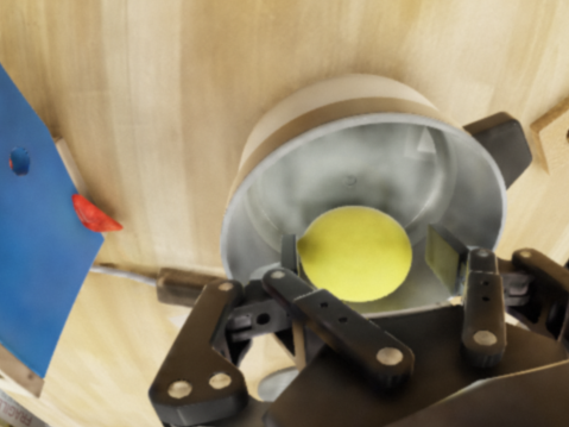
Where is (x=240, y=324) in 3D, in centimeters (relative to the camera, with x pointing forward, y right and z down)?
(11.7, -1.6, 4.0)

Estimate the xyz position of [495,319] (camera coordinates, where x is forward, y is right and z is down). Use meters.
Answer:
(0.075, 0.056, 0.029)

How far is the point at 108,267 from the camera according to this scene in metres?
0.229

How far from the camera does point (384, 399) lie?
6.6 centimetres

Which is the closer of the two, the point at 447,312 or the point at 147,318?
the point at 447,312

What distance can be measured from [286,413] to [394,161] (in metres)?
0.141

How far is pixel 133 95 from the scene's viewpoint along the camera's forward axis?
0.151m

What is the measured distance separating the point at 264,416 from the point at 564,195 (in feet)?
0.839

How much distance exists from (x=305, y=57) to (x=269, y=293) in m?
0.103

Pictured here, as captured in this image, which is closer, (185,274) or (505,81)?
(505,81)

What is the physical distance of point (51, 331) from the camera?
0.133 meters

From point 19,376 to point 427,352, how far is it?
0.158m

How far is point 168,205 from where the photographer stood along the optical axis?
0.194 meters

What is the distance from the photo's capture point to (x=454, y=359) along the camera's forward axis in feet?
0.237

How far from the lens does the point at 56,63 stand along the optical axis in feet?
0.446

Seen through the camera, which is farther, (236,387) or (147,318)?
(147,318)

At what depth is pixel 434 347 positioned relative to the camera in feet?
0.257
